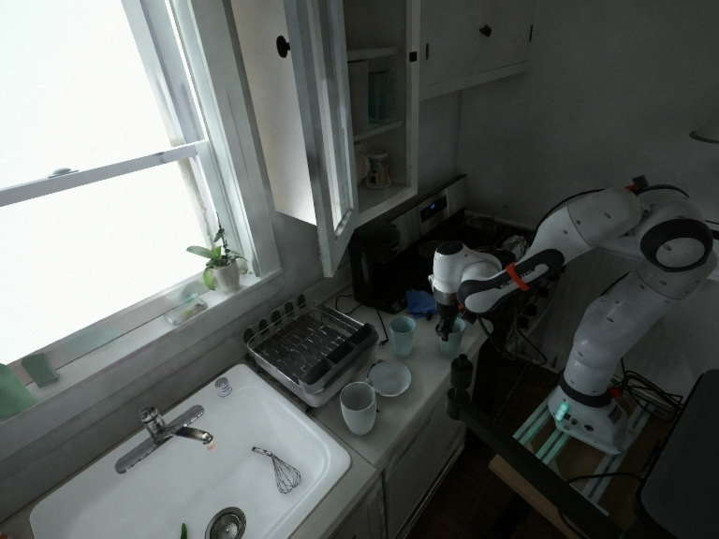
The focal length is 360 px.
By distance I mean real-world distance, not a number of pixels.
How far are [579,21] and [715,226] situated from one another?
101.6cm

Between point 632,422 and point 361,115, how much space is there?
1227 millimetres

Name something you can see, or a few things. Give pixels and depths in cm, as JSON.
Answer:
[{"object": "potted orchid", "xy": [213, 275], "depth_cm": 115.6}, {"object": "dish rack", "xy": [352, 371], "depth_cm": 112.2}, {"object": "open cabinet door", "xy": [326, 112], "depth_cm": 73.3}, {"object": "black coffee maker", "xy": [375, 267], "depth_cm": 155.8}, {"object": "white cup", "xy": [364, 406], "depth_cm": 106.2}, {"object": "cutlery caddy", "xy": [366, 332], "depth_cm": 120.7}]

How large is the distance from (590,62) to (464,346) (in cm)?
132.0

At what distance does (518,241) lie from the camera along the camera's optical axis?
5.242ft

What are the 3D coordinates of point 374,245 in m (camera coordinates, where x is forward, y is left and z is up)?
(1.344, -0.058, 0.090)

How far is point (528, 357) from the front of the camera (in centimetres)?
201.4

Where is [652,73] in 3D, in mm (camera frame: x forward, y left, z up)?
(1395, -1150, 768)

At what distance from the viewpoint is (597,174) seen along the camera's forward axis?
1668mm

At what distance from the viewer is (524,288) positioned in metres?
0.822

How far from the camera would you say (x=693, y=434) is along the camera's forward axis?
0.860m

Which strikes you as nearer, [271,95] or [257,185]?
[271,95]

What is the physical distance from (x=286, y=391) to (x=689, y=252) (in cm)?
108.0

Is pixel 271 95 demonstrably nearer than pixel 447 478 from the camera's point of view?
Yes

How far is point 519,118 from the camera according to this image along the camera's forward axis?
5.862 feet

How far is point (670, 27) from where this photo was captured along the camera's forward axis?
131.0 cm

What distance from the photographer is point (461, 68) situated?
123.8 centimetres

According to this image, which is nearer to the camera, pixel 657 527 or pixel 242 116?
pixel 657 527
